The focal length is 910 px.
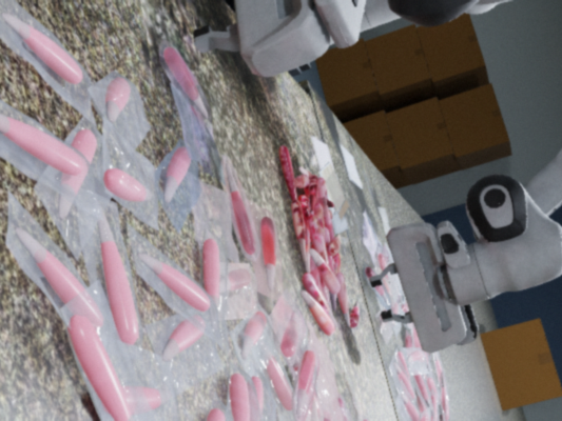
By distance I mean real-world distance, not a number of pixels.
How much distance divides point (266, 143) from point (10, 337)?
29.79 inches

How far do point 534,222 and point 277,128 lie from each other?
404 mm

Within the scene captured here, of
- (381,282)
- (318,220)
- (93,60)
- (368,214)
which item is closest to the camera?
(93,60)

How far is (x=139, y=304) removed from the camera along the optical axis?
681 mm

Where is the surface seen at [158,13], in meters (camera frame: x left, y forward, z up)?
(0.126, 0.944, 0.204)

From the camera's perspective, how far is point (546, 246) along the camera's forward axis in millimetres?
1325

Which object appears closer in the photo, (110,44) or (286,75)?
(110,44)

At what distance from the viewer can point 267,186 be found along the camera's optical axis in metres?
1.165

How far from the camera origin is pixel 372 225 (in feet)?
6.392

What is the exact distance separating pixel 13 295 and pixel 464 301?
0.955 metres

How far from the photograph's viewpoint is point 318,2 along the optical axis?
767mm

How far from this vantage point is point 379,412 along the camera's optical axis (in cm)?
141.8

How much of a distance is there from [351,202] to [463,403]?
43.03 inches

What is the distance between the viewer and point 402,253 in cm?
139.0

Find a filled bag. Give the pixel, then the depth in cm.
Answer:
[252,247], 94.2 cm

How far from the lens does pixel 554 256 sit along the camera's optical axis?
52.09 inches

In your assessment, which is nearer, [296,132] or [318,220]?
[318,220]

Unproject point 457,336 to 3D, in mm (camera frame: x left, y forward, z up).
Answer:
(-269, 1389, -192)
